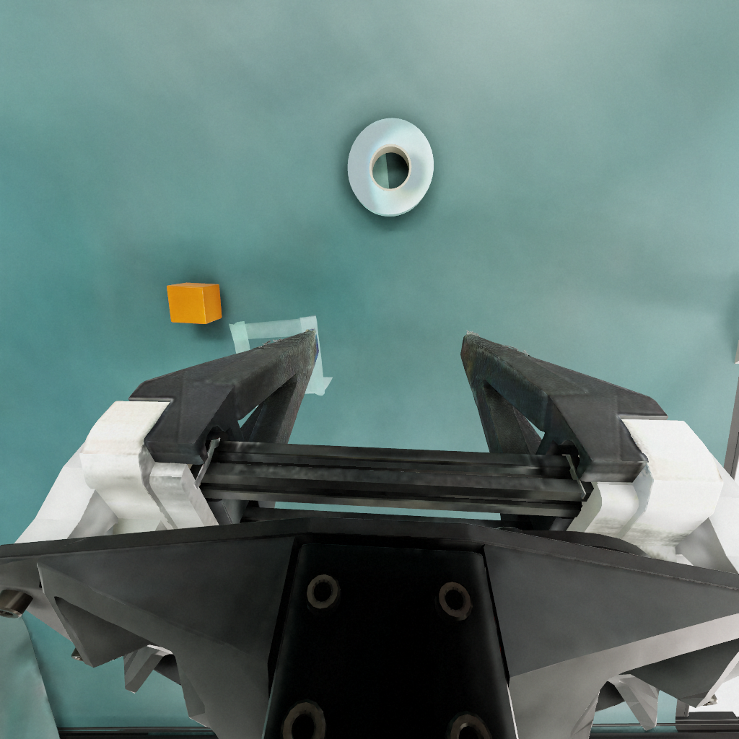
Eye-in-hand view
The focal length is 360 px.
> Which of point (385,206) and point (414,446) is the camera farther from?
point (414,446)
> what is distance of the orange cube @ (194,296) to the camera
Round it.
24 cm
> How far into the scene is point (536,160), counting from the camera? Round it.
23 cm
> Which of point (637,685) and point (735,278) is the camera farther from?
point (735,278)
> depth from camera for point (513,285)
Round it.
25 cm
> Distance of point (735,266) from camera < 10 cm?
no
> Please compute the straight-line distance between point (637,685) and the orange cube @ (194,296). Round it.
26 cm
